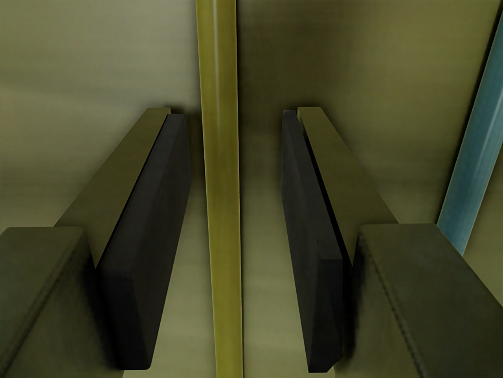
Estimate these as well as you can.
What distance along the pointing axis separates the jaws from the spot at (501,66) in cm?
0.6 cm
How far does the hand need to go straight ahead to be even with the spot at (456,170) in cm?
0.6 cm
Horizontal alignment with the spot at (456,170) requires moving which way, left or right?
right
